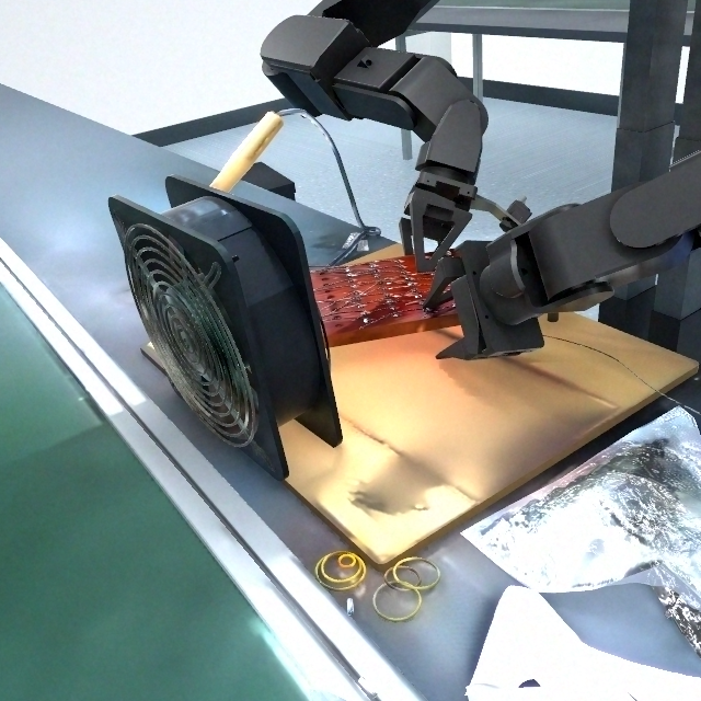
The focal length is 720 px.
the point at column 253, row 554 / the clear plastic bag @ column 578, row 541 distance	230 millimetres.
the power cord @ column 345, row 180 distance to camera	987 millimetres.
the black fan @ column 210, row 261-to-soldering iron @ column 241, row 168 depth gap	400 millimetres.
the point at column 480, row 403 rearward offset from the clear plastic bag @ column 578, row 541	166 millimetres.
the point at column 253, row 554 vs the point at column 621, row 630 nearer	The point at column 621, row 630.
the point at column 640, row 364 depth	665 millimetres.
the point at column 635, row 263 range from camera	513 millimetres.
the point at column 211, row 389 rearward offset from the point at column 688, row 618	241 millimetres.
